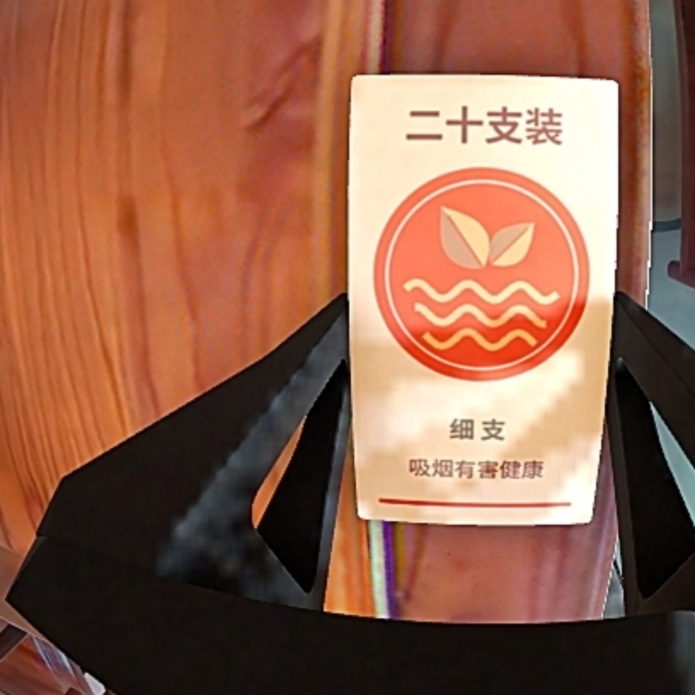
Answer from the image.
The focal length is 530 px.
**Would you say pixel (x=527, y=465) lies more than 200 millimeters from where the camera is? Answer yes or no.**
No.

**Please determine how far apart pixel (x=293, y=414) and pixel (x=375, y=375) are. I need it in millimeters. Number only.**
34

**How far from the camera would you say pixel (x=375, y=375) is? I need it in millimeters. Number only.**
114

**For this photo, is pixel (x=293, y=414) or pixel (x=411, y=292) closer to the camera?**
pixel (x=293, y=414)

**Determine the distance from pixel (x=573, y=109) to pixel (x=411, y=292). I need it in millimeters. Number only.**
49

